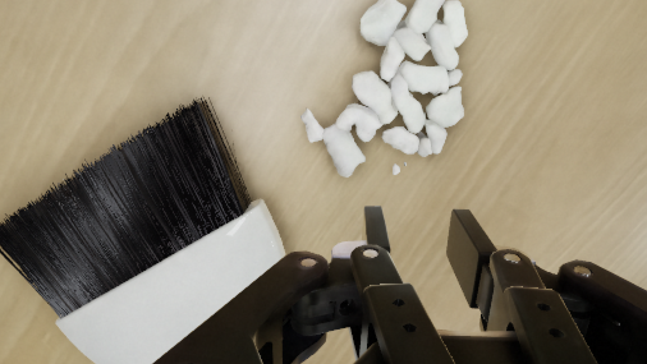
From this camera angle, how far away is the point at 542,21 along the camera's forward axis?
22.1 cm

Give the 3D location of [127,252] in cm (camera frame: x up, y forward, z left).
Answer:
(-3.9, 24.4, 10.9)

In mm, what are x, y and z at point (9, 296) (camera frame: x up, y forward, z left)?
(-74, 286, 201)

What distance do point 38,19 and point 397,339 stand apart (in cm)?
24.9

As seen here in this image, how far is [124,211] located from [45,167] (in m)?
0.061

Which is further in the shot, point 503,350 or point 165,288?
point 165,288

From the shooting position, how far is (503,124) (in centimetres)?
23.9

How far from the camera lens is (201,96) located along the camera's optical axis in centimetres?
24.1

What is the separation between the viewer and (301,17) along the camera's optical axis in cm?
22.6

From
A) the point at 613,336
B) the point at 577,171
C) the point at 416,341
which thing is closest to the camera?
the point at 416,341

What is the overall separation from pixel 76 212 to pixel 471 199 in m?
0.227

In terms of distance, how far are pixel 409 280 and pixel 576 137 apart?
0.433ft

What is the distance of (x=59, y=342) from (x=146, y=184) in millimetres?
146

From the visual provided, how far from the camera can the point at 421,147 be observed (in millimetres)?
240

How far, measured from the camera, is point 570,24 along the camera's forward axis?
0.221 m

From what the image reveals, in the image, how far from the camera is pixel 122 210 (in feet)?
0.789

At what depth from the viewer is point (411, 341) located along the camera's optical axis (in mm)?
85

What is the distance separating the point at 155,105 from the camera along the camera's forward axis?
0.800 feet

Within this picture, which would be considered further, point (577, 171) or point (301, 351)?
point (577, 171)

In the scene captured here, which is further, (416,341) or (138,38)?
(138,38)

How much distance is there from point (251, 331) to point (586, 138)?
0.756ft

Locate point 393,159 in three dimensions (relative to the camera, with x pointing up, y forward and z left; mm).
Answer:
(13, 248, -41)

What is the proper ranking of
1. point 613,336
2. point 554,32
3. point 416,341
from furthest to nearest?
point 554,32 → point 613,336 → point 416,341
